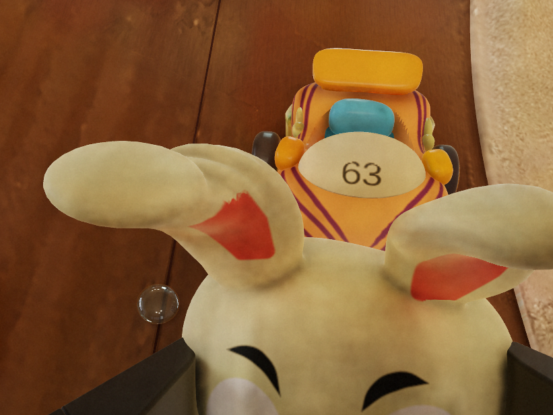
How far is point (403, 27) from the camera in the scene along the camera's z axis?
14.46 inches

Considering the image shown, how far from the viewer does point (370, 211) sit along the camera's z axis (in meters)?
0.22

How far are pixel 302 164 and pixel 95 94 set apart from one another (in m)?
0.16

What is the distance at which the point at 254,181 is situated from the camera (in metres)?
0.08

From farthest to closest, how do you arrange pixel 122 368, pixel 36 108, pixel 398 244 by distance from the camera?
pixel 36 108 > pixel 122 368 > pixel 398 244

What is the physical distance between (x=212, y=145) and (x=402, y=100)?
0.20 metres

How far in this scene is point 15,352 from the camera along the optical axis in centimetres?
25.5

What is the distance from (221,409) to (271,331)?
14 mm

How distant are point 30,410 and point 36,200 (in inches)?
4.06

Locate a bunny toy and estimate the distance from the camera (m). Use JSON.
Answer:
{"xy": [373, 328], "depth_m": 0.084}

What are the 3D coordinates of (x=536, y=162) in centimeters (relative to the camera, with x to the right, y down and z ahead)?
(13.4, -2.3, 30.2)

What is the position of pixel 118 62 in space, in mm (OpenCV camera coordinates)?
(-93, -86, 350)

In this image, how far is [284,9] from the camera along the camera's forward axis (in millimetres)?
377

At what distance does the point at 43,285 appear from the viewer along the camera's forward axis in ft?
0.89

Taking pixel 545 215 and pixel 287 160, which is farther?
pixel 287 160

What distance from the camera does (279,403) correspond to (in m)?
0.09

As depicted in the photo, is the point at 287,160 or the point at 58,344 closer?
the point at 287,160

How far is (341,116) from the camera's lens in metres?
0.25
